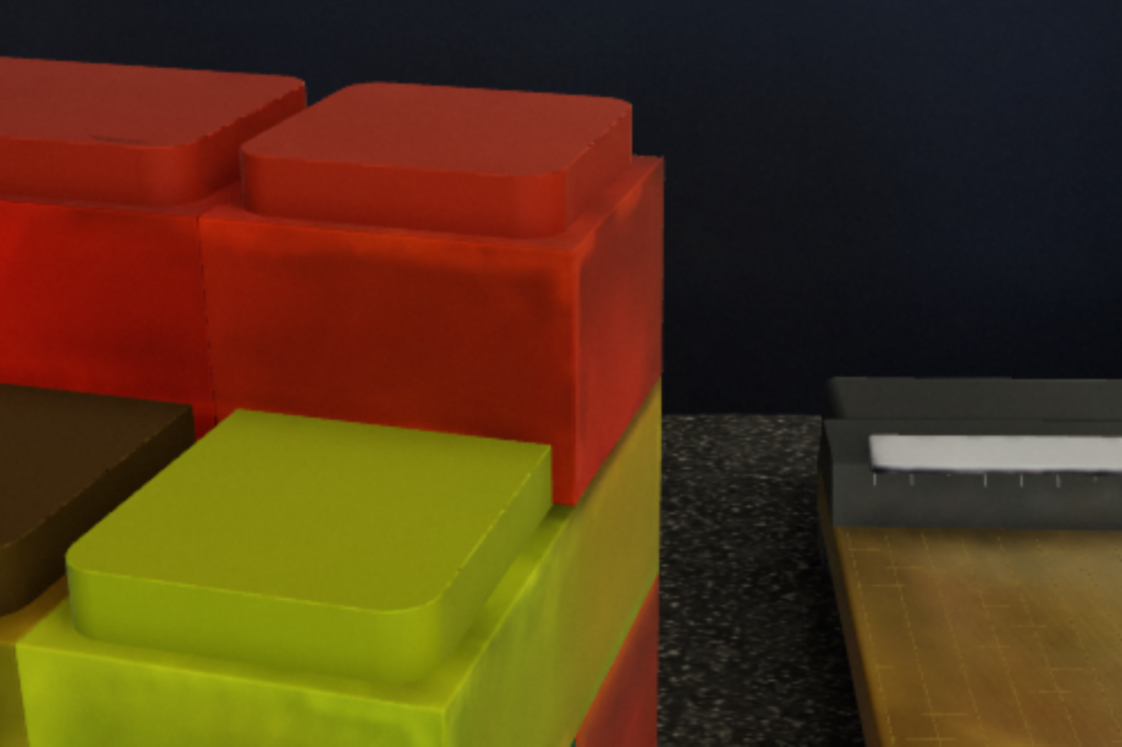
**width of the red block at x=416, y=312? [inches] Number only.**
5.0

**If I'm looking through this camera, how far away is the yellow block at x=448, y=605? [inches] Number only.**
14.4

